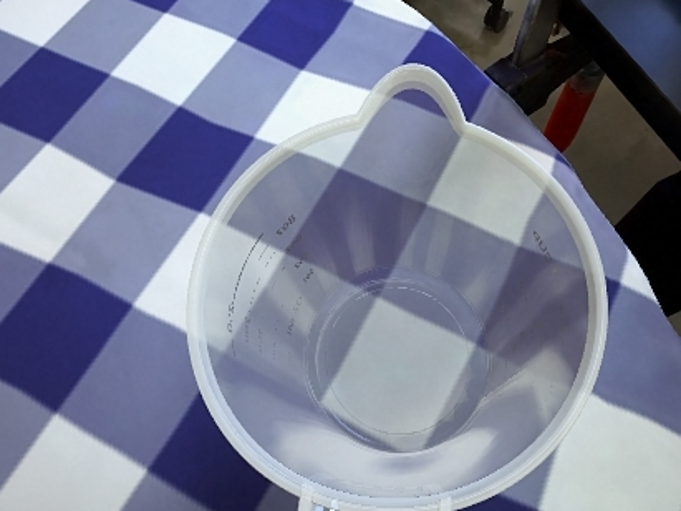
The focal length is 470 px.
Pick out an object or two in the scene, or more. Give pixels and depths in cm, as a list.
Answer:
- clear container [448,311]: 17.3 cm

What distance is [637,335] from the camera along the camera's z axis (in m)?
0.163

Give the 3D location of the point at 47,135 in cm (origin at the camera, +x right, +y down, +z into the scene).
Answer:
(-12.7, -5.4, 23.0)

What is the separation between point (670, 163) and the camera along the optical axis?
0.974 metres

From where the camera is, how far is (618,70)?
0.598ft

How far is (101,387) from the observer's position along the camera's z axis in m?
0.183

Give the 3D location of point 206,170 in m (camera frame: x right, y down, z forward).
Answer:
(-0.055, -0.037, 0.213)

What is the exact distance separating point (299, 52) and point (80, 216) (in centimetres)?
12.1

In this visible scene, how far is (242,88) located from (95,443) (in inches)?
6.15

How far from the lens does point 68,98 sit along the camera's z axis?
9.32 inches

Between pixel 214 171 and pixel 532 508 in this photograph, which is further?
pixel 214 171

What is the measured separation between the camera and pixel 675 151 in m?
0.172

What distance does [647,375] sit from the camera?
0.516ft

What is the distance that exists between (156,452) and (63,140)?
5.64 inches

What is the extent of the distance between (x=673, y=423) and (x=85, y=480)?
201mm

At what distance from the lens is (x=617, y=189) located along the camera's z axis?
0.968 meters
